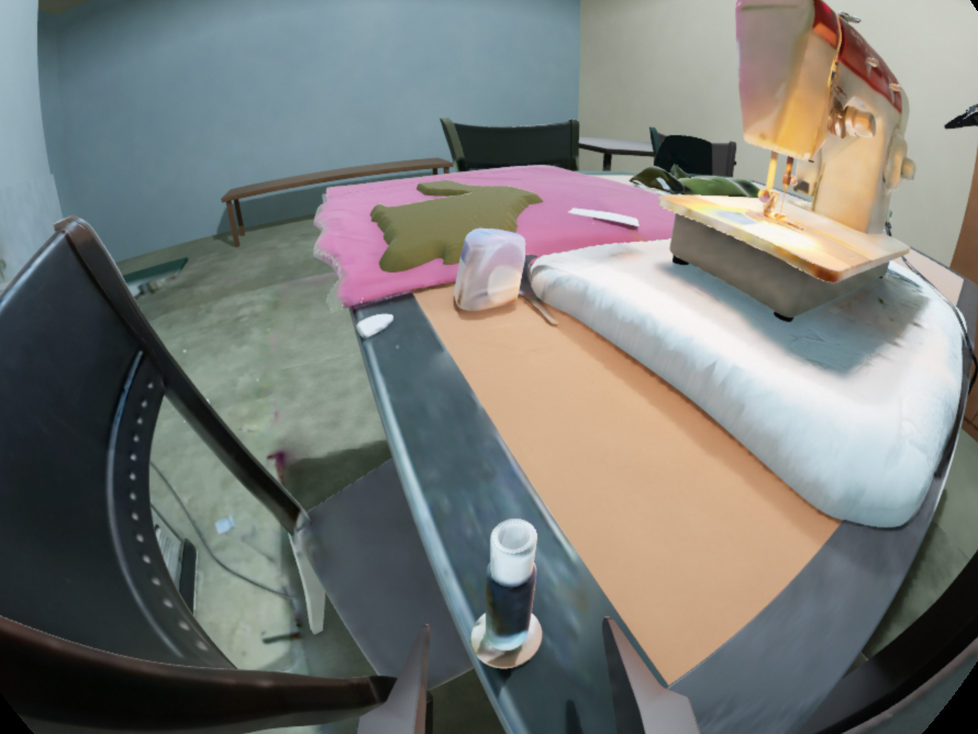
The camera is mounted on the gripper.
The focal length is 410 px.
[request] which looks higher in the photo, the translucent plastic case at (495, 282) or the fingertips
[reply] the translucent plastic case at (495, 282)
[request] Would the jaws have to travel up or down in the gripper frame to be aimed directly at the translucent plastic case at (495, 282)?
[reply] up
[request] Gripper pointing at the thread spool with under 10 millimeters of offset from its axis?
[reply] nope
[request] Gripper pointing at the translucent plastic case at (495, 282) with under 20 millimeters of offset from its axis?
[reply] nope
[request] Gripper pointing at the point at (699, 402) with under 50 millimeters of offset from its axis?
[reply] nope
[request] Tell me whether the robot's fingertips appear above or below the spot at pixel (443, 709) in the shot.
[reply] above
